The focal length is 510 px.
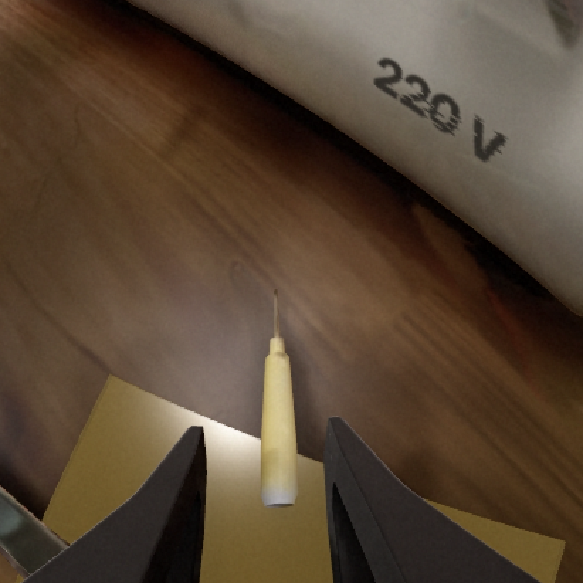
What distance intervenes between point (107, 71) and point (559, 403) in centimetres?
22.1

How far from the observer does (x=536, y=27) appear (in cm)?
9.1

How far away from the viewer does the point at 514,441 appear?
0.475 ft

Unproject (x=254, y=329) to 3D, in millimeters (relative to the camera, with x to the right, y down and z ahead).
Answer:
(-11, 12, 156)

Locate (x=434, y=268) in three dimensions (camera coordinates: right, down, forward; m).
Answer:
(0.048, -0.008, 0.168)

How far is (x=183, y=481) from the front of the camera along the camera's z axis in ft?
0.274

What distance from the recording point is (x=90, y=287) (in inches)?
6.26

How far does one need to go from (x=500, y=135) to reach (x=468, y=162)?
0.013 meters

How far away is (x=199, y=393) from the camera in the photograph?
0.481ft

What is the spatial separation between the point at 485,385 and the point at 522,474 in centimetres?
3.1

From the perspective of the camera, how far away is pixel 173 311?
157mm

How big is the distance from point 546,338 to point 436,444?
0.055 m

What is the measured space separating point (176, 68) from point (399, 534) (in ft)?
0.657

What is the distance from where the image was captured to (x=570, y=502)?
0.449ft

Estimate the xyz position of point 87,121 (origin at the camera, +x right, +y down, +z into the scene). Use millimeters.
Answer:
(-82, -69, 189)

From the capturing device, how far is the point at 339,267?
0.166 metres

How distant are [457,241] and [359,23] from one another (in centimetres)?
8.5

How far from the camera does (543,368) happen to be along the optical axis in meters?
0.155
